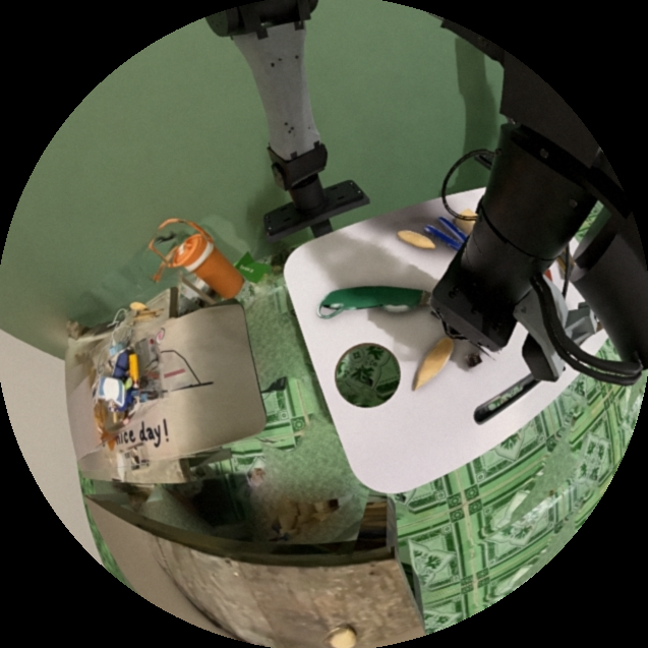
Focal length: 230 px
Prompt: I'd like to know how much farther the orange water bottle at <236, 285> is than the leaf shaped wooden carving at <432, 359> from where the camera is. I need it in cm. No need to be exact. Return JSON.
Response: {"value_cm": 36}

Prompt: What is the distance between the camera and the blue handled cutting pliers at <449, 239> in cm? No need to be exact. Return JSON.
Response: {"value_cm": 29}

Prompt: The black slot strip at <485, 411> nearer to the lens than the spot at <487, 518>? Return JSON.
Response: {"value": true}

